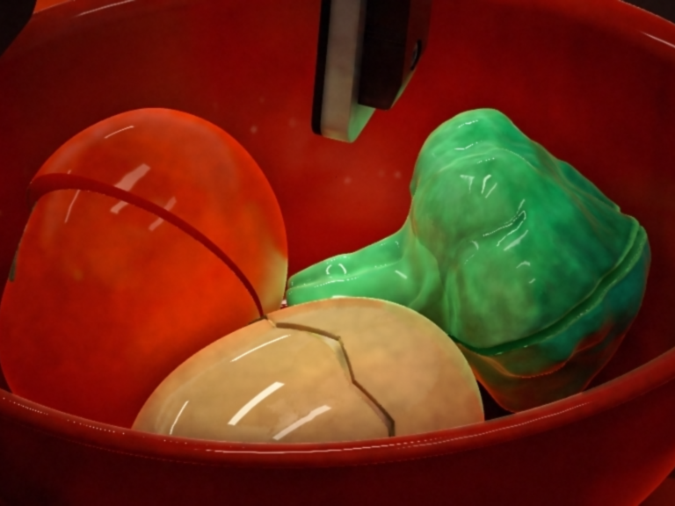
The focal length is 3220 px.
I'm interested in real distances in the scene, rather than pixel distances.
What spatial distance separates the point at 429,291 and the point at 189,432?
6.5 cm

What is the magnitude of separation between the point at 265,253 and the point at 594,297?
2.20 inches

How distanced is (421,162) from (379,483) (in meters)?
0.096

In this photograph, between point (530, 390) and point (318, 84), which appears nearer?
point (318, 84)

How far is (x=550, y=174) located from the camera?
553 mm

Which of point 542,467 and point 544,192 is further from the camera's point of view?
point 544,192

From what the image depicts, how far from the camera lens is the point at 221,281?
53.2 cm

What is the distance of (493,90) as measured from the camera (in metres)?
0.601

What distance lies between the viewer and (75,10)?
0.592m

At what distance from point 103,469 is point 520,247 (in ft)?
0.302

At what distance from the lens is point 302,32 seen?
60.6cm

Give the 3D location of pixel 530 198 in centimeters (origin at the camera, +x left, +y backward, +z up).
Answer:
(-3.2, -54.3, 0.9)

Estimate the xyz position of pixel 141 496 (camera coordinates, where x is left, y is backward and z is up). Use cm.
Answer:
(3.0, -48.5, -3.7)

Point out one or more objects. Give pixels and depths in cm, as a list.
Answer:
- broccoli [506,264]: 53.8 cm

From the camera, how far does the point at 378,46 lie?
50.9 cm

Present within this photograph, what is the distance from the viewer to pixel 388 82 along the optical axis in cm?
51.1

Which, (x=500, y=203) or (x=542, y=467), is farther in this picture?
(x=500, y=203)

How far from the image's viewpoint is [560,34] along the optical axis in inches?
23.27
